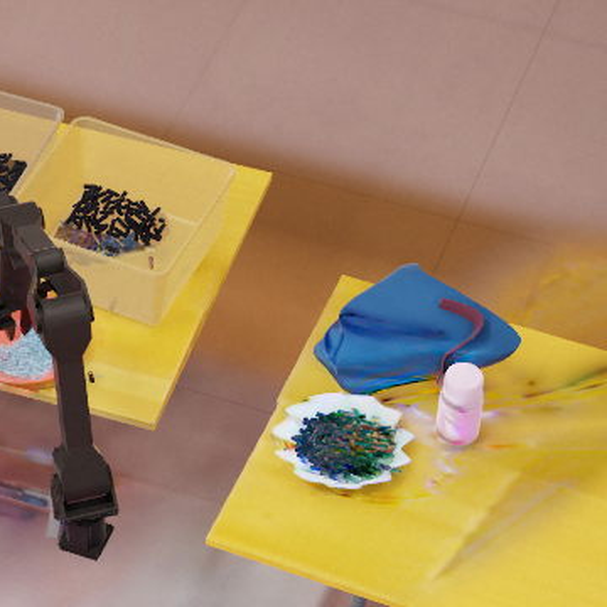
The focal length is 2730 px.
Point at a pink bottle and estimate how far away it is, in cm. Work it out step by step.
Position in the image: (454, 434)
Opposite edges: (437, 421), (479, 426)
Size in the image = sqrt((479 - 437)^2 + (426 - 421)^2) = 42 px
Physical size ≈ 6.3 cm
Depth = focal length * physical size / size in the image = 2730 * 6.3 / 42 = 409.5 cm
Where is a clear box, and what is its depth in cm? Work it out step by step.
Position in the image: (201, 182)
Opposite edges: (24, 185), (208, 250)
Size in the image = sqrt((208 - 24)^2 + (250 - 185)^2) = 195 px
Physical size ≈ 31.5 cm
Depth = focal length * physical size / size in the image = 2730 * 31.5 / 195 = 441.0 cm
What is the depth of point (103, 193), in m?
4.494
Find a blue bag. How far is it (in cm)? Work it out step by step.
Position in the image: (370, 354)
Opposite edges: (340, 386), (472, 300)
Size in the image = sqrt((472 - 340)^2 + (386 - 300)^2) = 158 px
Physical size ≈ 24.2 cm
Depth = focal length * physical size / size in the image = 2730 * 24.2 / 158 = 418.1 cm
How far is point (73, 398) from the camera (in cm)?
386.5
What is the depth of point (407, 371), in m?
4.171
